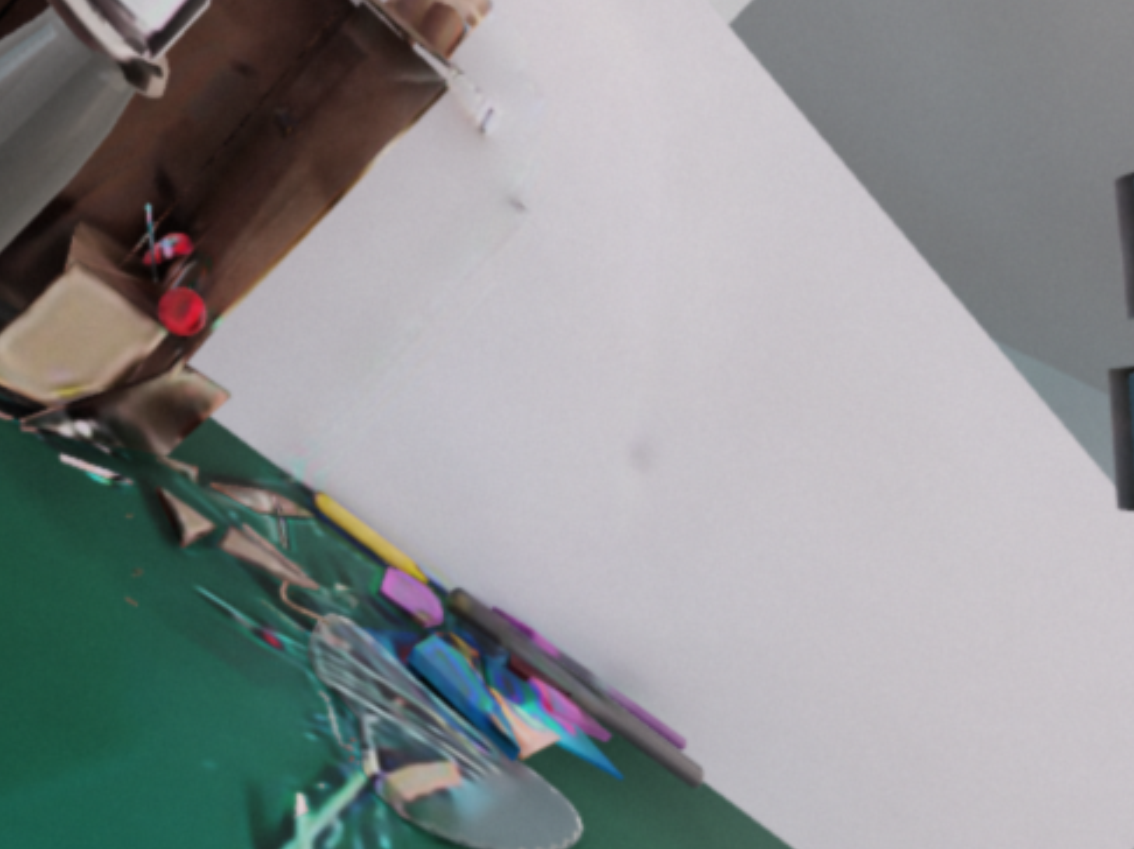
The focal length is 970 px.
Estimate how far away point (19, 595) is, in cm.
40.2
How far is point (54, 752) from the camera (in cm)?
35.3
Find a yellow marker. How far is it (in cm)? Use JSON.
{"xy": [381, 544], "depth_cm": 70.9}
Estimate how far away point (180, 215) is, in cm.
59.4
